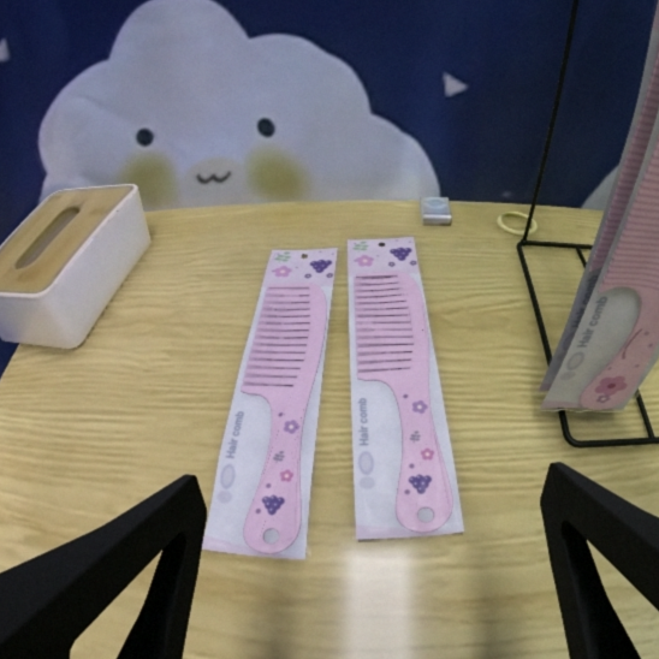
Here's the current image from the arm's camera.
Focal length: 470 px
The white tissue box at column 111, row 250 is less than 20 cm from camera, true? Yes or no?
No.
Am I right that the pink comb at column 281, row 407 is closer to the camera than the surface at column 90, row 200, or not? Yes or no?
Yes.
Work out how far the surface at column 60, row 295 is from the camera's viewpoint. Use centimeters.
31.8 cm.
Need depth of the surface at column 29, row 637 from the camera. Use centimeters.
4.5 cm.
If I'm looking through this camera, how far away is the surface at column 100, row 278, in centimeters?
36.7 cm.
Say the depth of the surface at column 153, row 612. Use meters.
0.087 m.
